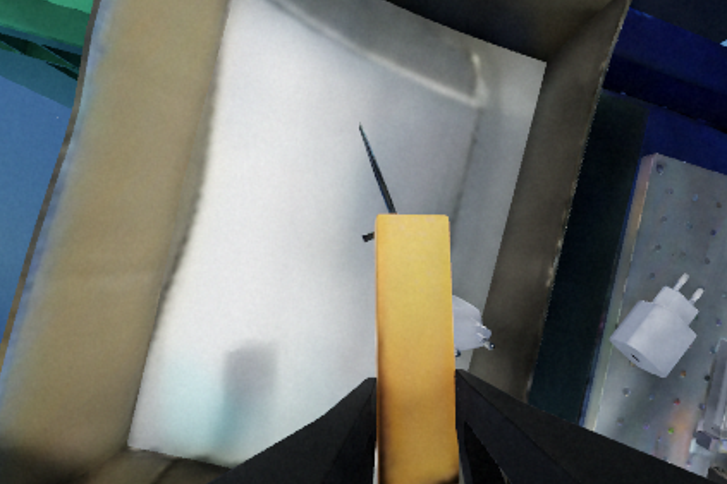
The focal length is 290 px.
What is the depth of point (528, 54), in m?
0.233
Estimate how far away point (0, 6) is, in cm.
21.0
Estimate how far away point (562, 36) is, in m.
0.209
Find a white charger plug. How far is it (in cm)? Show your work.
Location: (655, 333)
Opposite edges: (632, 363), (684, 296)
Apparent size = √((684 − 632)² + (363 − 296)²) = 85 px
True size ≈ 6.5 cm
Depth = focal length × true size ÷ apparent size = 290 × 6.5 ÷ 85 = 22.2 cm
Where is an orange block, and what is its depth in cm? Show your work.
Location: (425, 371)
Opposite edges: (375, 354), (453, 354)
Apparent size = 453 − 375 = 78 px
True size ≈ 2.3 cm
Depth = focal length × true size ÷ apparent size = 290 × 2.3 ÷ 78 = 8.6 cm
